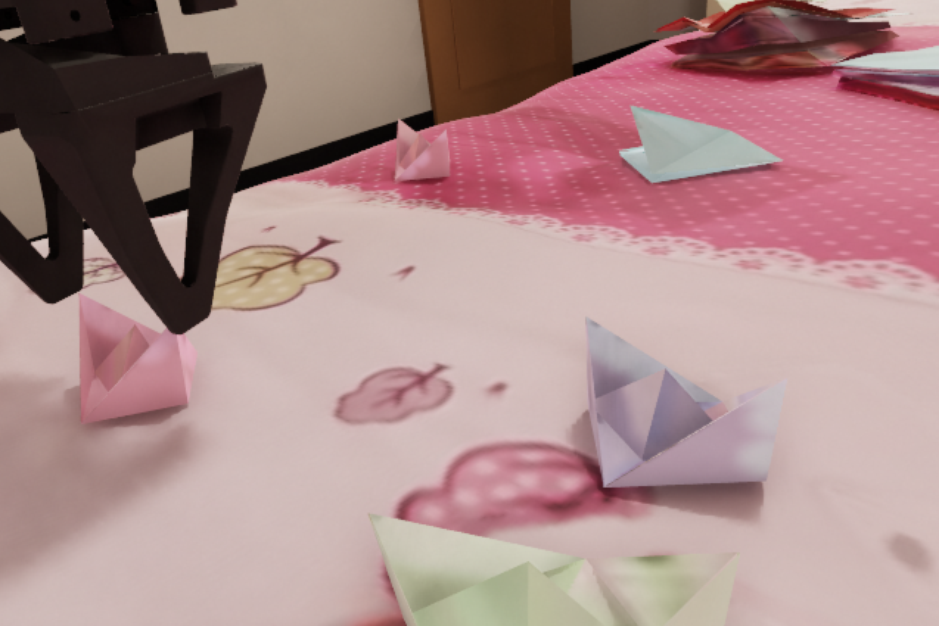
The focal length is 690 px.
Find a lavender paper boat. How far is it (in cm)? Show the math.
Position in the image: (655, 448)
Edge pixels: (588, 402), (782, 397)
Apparent size = √((782 − 588)² + (402 − 397)²) = 194 px
True size ≈ 4.6 cm
Depth = focal length × true size / apparent size = 690 × 4.6 / 194 = 16.4 cm
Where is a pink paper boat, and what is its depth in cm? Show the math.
Position in the image: (112, 377)
Edge pixels: (79, 358), (197, 356)
Apparent size = √((197 − 79)² + (358 − 356)²) = 118 px
True size ≈ 4.0 cm
Depth = focal length × true size / apparent size = 690 × 4.0 / 118 = 23.4 cm
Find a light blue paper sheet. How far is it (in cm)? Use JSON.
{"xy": [935, 59], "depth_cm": 49.5}
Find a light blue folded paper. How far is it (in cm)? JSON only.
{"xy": [695, 150], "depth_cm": 42.6}
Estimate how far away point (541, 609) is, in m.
0.118
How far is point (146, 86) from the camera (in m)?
0.164
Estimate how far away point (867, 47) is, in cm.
61.6
